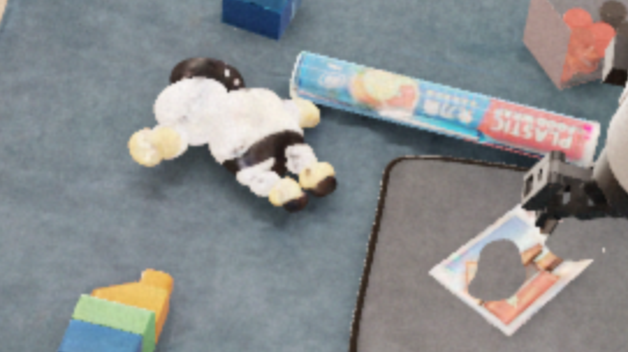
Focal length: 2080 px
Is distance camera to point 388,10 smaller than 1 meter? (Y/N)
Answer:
N
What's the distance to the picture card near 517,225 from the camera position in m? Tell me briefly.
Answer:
I'd say 1.91 meters.
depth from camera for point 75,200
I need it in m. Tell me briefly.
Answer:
I'd estimate 1.90 meters.
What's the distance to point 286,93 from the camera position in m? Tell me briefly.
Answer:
Roughly 2.02 meters.
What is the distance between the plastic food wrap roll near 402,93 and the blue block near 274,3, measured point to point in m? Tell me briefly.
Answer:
Around 0.17 meters.
